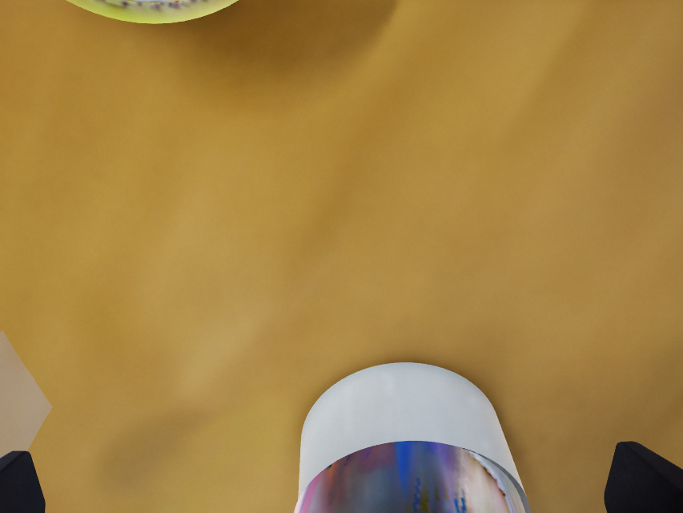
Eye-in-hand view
How far would I have to move to get from the spot at pixel <324, 302> to the plain white tape roll at pixel <343, 419> in a straight line?
approximately 44 millimeters
Can you see whether the spot at pixel <235, 472> or the plain white tape roll at pixel <343, 419> is farther from the camera?
the spot at pixel <235, 472>
Compared with the spot at pixel <348, 74>, is the spot at pixel <183, 356> closer to the camera? Reply YES or NO.
NO
How far away from the viewer does the spot at pixel <51, 450> sit?
approximately 269 millimeters
i need the depth for the spot at pixel <630, 452>
approximately 102 millimeters
Estimate how far from the lens the spot at pixel <462, 504> is.
approximately 189 millimeters
How much is the distance from the spot at pixel <630, 452> to the spot at pixel <348, 74>?
approximately 141 millimeters
Along the viewing direction, how far away is the spot at pixel <324, 302>?
approximately 239 millimeters
